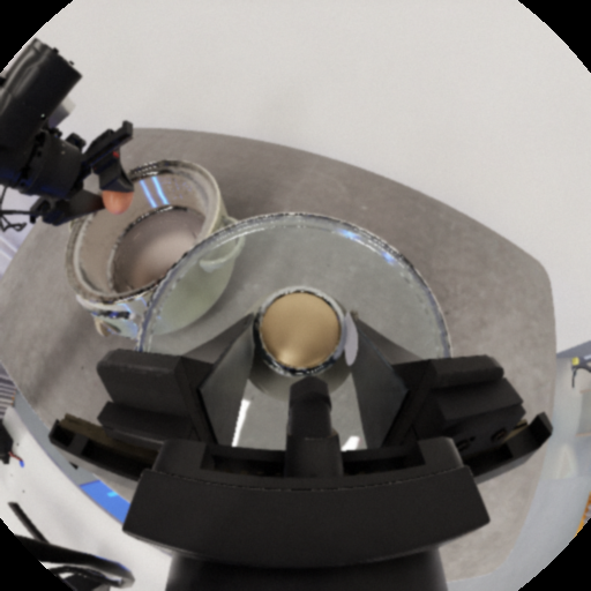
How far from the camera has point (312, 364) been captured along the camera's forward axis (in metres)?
0.111

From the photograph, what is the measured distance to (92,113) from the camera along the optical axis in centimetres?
55.4

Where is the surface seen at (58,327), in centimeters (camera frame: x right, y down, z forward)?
(-44.9, 6.0, 33.1)

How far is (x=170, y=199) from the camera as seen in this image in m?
0.370

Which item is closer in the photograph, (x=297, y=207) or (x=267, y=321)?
(x=267, y=321)

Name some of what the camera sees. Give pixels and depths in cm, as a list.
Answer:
- brown egg (116, 201): 23.2 cm

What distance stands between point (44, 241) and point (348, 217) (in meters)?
0.728

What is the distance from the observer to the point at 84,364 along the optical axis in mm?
313

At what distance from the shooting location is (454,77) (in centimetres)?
25.7

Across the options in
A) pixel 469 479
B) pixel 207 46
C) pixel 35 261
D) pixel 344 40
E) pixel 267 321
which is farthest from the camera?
pixel 35 261

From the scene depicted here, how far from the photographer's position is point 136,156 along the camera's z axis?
1.715 feet

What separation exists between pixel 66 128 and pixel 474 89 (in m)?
1.469

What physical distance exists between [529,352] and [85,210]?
2.532 feet

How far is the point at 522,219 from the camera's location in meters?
0.414

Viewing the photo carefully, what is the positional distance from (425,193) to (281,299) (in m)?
0.548

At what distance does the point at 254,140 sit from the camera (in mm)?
546

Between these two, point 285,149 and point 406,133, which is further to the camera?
point 285,149

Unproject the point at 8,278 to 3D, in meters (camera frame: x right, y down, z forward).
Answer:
(-0.756, -0.044, 0.359)
